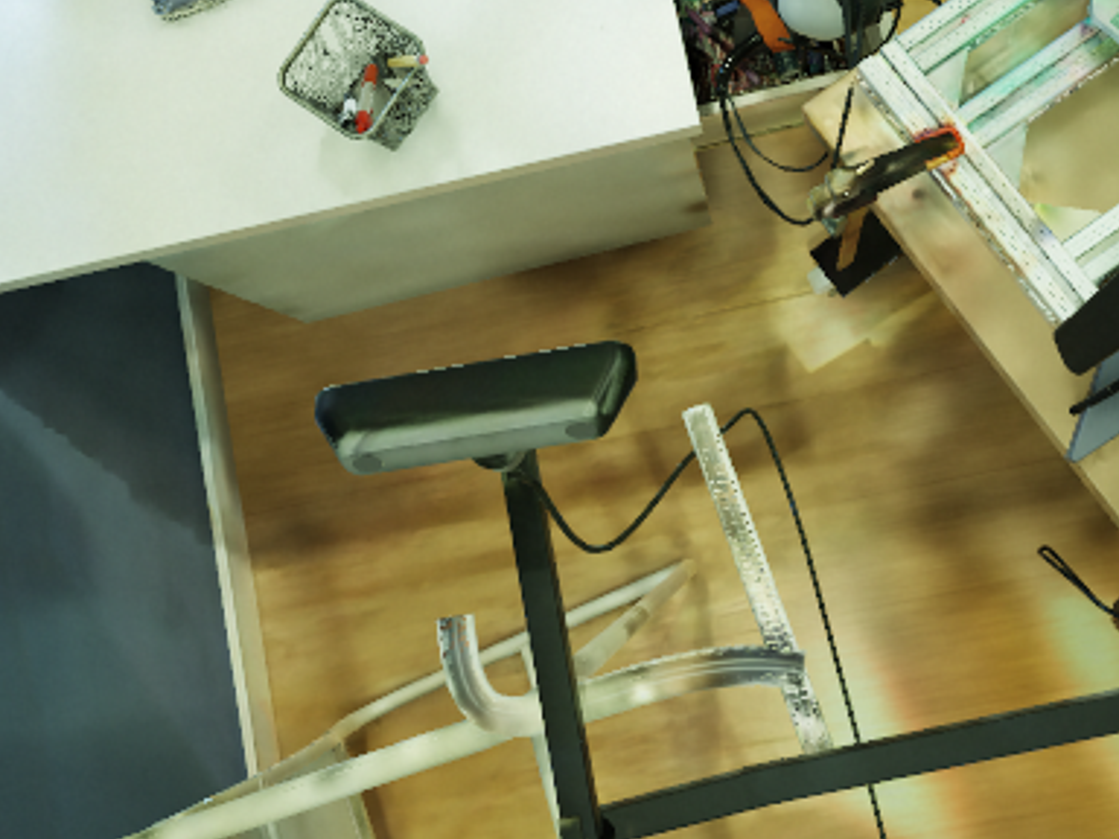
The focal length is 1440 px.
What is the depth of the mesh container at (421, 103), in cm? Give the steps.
True size ≈ 12.7 cm
Edge pixels: (303, 32), (424, 113)
Size in pixels = √((424 - 303)² + (113 - 32)²) = 146 px
Depth = focal length · true size / size in pixels = 1440 · 12.7 / 146 = 125.3 cm
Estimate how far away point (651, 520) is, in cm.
189.2
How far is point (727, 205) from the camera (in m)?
1.957
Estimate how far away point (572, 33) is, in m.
1.259
